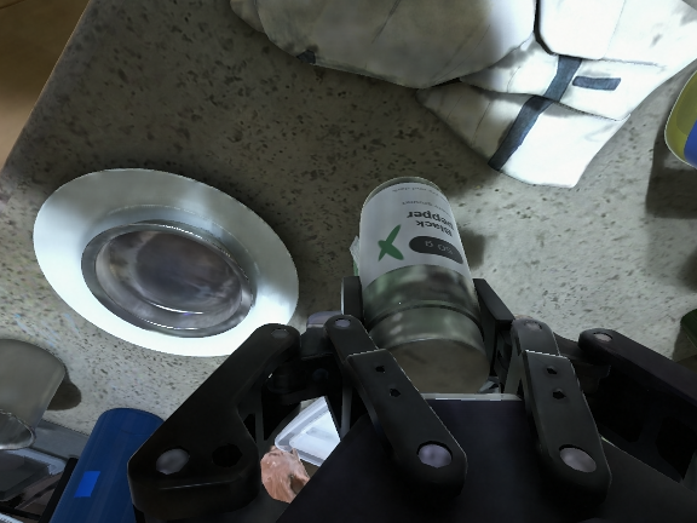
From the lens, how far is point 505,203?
0.337 metres

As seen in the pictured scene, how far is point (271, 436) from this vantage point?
11.5 centimetres

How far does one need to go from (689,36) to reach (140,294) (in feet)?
1.503

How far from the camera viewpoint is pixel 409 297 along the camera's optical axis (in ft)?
0.447

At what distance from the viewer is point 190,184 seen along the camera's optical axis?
0.304 metres

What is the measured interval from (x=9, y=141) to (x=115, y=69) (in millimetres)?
340

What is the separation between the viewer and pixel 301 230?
14.03 inches

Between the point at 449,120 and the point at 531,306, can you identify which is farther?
the point at 531,306

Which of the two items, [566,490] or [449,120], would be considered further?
[449,120]

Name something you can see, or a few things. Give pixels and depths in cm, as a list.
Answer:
- small spice jar (402, 259): 14.9 cm
- bowl (144, 276): 38.3 cm
- silver container (22, 377): 43.6 cm
- dish rack (71, 463): 64.4 cm

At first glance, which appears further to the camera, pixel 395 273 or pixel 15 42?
pixel 15 42

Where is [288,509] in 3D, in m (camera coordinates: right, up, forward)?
(-0.010, -0.043, 0.073)

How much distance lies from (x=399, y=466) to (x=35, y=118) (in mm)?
347

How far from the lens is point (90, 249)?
0.335 metres

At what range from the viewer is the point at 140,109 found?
0.287m

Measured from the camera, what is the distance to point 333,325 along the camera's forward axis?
12.5 centimetres

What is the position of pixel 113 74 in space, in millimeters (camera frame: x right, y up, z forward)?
(-153, 122, 272)

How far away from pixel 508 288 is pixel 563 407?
33.1cm
